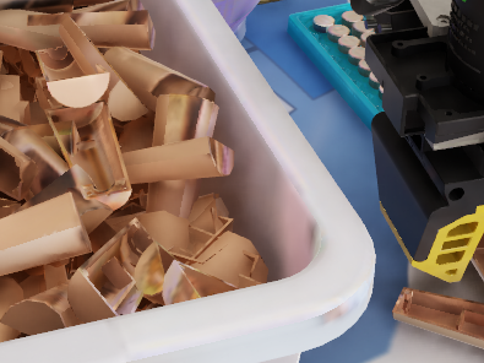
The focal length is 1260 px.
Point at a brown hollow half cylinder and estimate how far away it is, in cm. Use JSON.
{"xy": [104, 150], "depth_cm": 42.4}
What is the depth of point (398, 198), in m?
0.477
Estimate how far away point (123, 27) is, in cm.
47.5
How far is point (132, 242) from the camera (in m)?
0.403
